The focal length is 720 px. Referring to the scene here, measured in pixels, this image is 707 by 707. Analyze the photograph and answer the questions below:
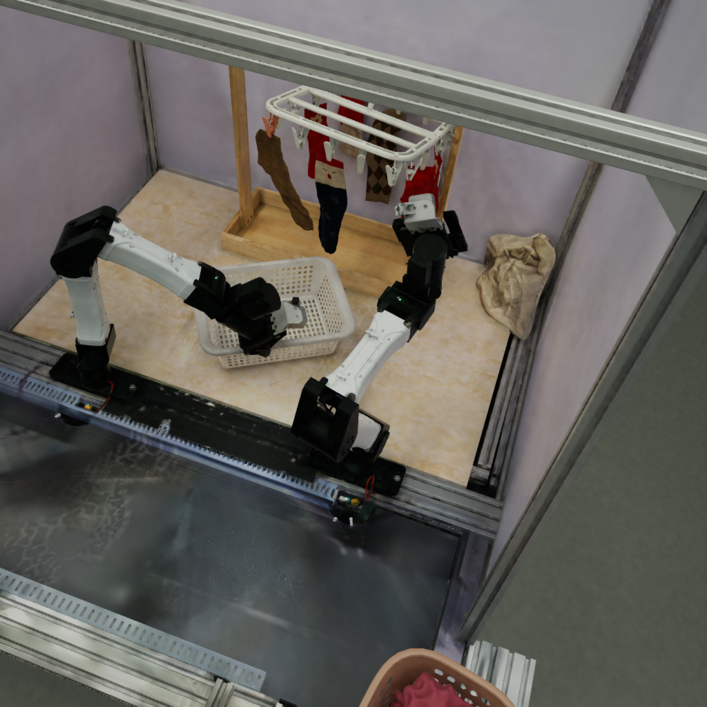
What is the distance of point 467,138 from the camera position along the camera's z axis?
1.77 metres

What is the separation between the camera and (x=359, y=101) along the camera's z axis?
177.1 cm

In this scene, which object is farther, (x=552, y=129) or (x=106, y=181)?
(x=106, y=181)

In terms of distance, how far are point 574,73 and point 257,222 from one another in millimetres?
893

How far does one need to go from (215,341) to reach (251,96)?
688 mm

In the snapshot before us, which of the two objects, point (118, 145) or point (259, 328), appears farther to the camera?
point (118, 145)

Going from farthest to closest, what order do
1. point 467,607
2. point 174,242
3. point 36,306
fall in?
point 174,242 → point 36,306 → point 467,607

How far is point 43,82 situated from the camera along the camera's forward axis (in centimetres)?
160.7

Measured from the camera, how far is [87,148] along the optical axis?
184.0 cm

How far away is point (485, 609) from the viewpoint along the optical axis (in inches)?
47.09

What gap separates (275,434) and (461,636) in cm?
55.5

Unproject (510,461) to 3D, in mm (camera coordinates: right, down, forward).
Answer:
(355, 244, 1628)

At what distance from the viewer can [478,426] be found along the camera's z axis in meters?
1.61

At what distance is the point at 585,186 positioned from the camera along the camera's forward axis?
5.621 ft

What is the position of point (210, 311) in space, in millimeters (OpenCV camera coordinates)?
(-275, -81, 1380)

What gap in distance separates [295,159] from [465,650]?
4.300 ft

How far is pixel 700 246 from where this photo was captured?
1.971 feet

